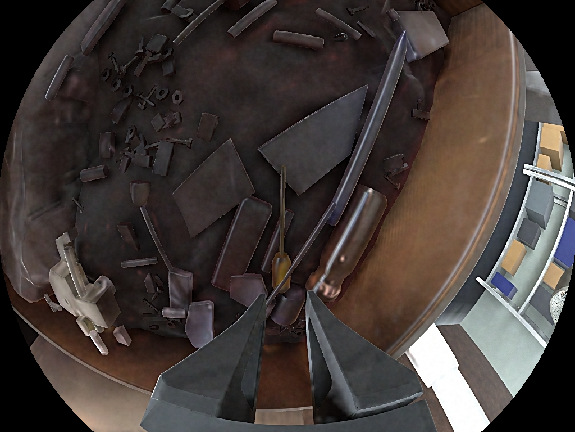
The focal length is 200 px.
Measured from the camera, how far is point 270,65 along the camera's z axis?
0.087 meters

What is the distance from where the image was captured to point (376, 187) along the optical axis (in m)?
0.134

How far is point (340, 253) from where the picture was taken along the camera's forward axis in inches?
4.85

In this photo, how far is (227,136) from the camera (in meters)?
0.105

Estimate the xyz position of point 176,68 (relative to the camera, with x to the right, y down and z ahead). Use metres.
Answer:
(-0.063, -0.082, 0.078)

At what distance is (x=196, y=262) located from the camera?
4.73 inches

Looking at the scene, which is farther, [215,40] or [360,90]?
[360,90]

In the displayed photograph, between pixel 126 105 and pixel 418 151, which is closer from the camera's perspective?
pixel 126 105

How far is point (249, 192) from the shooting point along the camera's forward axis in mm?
112

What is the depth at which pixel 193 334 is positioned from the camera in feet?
0.390

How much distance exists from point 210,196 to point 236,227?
0.024 meters

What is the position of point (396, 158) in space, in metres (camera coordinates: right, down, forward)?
(0.076, -0.040, 0.121)

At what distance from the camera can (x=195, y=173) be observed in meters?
0.105

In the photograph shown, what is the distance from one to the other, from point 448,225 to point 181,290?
16.8cm

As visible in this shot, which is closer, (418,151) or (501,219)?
(418,151)

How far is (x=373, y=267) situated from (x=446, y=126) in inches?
4.79

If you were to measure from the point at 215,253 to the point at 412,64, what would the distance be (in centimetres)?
19.9

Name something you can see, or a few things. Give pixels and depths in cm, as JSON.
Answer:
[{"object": "pen", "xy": [376, 111], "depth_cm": 9.1}, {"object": "cream plastic mechanism", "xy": [83, 298], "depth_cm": 6.2}, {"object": "small yellow screwdriver", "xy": [278, 263], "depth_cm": 12.2}]
